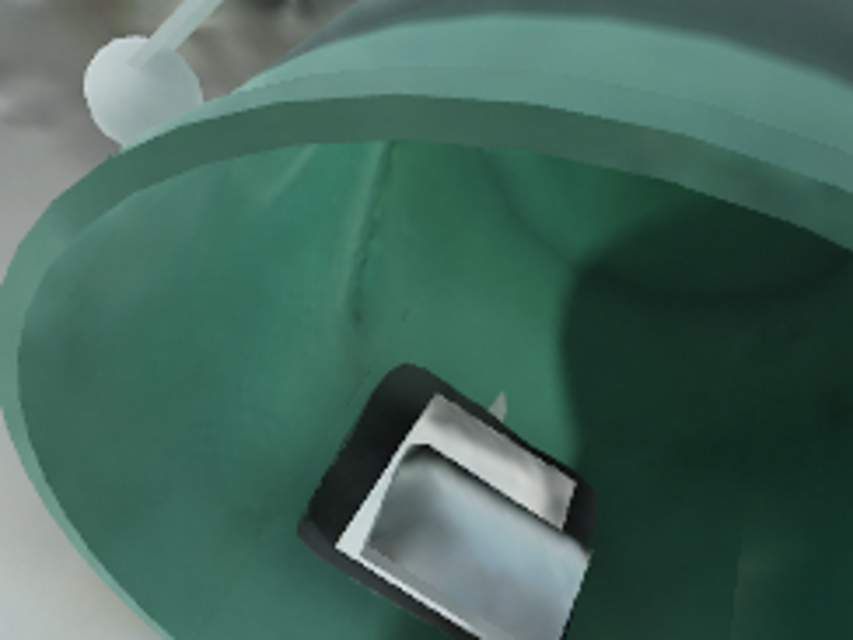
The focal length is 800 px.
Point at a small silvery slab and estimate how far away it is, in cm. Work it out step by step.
Location: (522, 575)
Edges: (384, 494), (569, 609)
Span in pixels = √((569 − 384)² + (609 − 494)²) = 218 px
Physical span ≈ 4.9 cm
Depth = focal length × physical span / span in pixels = 800 × 4.9 / 218 = 18.0 cm
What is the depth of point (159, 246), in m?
0.14
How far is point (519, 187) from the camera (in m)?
0.30
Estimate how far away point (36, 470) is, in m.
0.14
